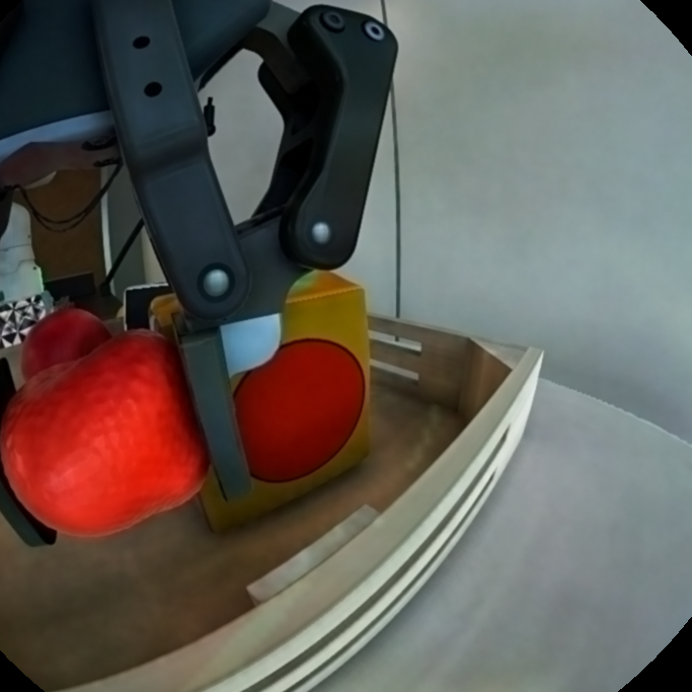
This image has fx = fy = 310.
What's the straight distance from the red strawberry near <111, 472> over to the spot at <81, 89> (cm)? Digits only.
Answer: 5.7
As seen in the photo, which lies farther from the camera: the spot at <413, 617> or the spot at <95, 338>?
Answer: spot at <95, 338>
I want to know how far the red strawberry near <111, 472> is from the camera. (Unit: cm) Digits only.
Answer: 3.3
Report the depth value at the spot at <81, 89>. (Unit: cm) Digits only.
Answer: 2.3
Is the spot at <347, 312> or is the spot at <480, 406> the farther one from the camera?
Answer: spot at <480, 406>
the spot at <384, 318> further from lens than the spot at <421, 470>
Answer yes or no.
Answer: Yes.
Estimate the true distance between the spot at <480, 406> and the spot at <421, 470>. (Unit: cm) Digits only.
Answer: 4.7
